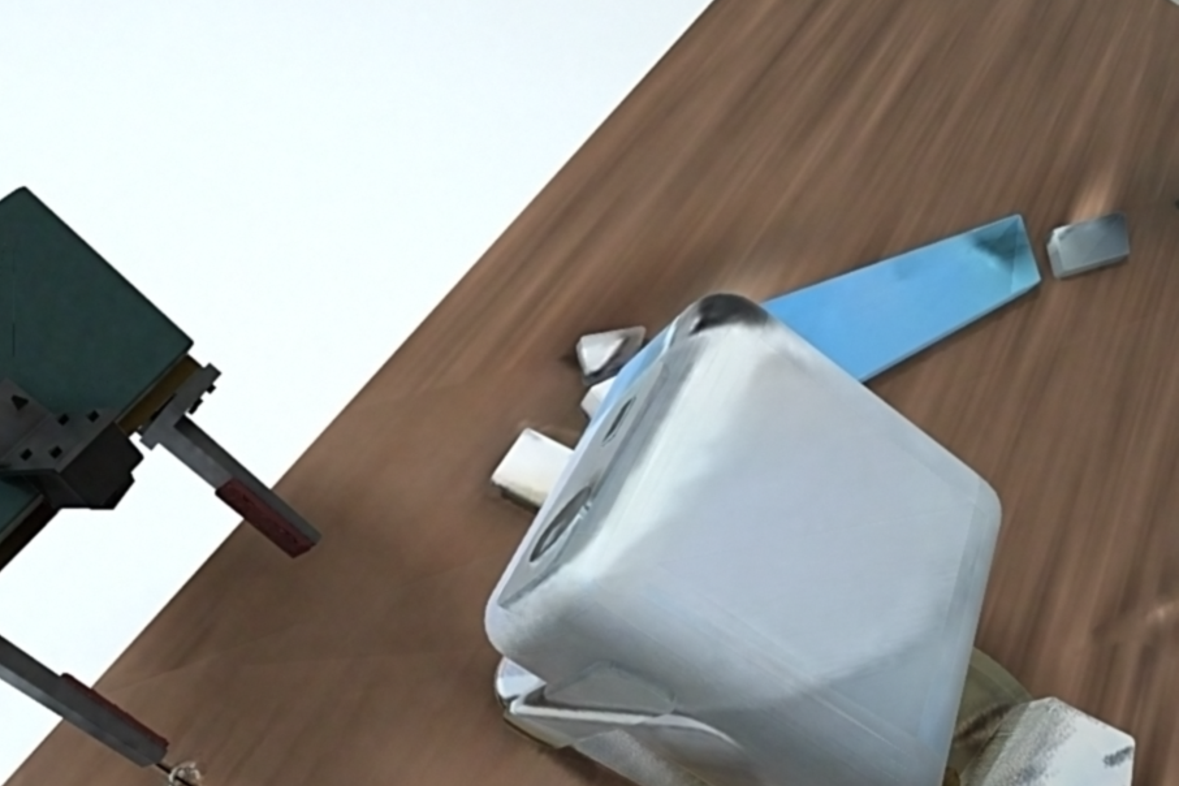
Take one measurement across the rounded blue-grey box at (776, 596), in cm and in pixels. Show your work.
Physical size ≈ 18.4 cm
Edges: (561, 474), (960, 702)
Apparent size = √((960 − 561)² + (702 − 474)²) = 460 px
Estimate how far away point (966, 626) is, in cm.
36.8
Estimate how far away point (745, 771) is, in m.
0.363
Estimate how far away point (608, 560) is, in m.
0.312
